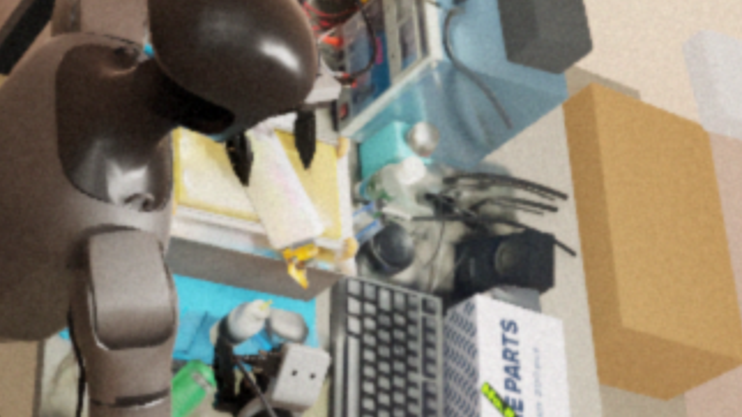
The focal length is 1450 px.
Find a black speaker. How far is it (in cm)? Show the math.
Pixel: (471, 275)
Opposite edges: (454, 269), (555, 260)
Apparent span = sqrt((555 - 454)^2 + (269 - 260)^2) = 101 px
Actual span: about 12.6 cm
Depth = focal length * actual span / apparent span = 1450 * 12.6 / 101 = 180.9 cm
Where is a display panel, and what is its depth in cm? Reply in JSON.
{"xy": [282, 220], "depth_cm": 151.3}
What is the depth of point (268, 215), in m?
1.506
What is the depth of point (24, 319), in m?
1.248
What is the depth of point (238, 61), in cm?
105.7
